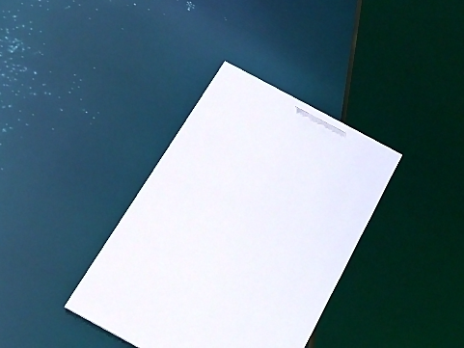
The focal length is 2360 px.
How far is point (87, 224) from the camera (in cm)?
107.8
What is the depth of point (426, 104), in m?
2.55
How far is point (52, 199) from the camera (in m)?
1.08
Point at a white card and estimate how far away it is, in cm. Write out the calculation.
Location: (232, 238)
Opposite edges: (144, 184), (335, 285)
Size in pixels = sqrt((335 - 144)**2 + (285 - 184)**2) = 216 px
True size ~ 10.1 cm
Depth = focal length * true size / size in pixels = 2360 * 10.1 / 216 = 110.4 cm
